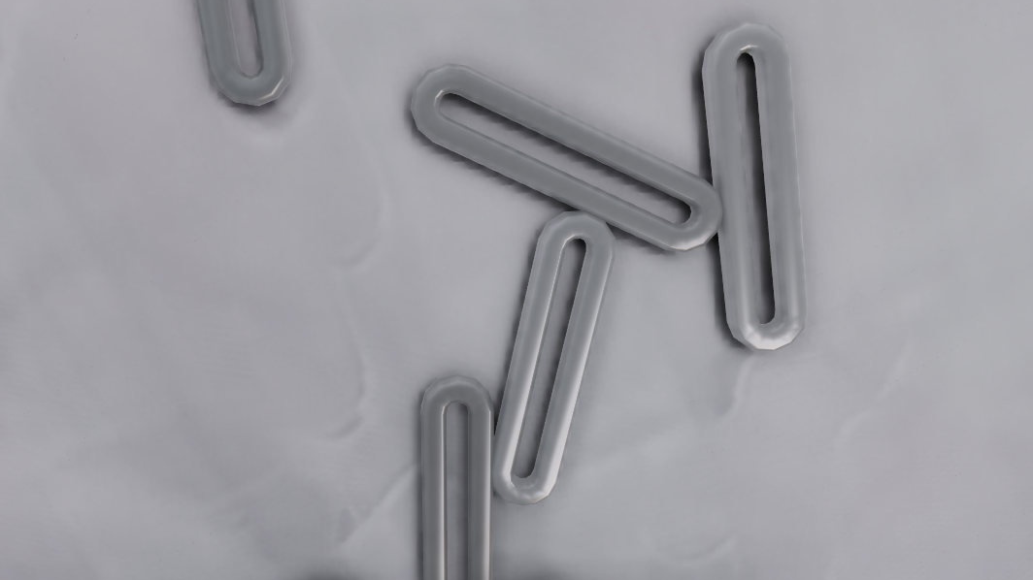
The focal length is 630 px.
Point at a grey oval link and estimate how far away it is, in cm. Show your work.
Pixel: (723, 58)
Endpoints: (742, 21), (766, 351)
Size in pixels = √((766 − 742)² + (351 − 21)²) = 331 px
Real size ≈ 5.9 cm
Distance from the camera = focal length × real size ÷ size in pixels = 630 × 5.9 ÷ 331 = 11.2 cm
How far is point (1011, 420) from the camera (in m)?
0.125
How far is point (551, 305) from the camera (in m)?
0.116
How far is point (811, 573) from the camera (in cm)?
13.3
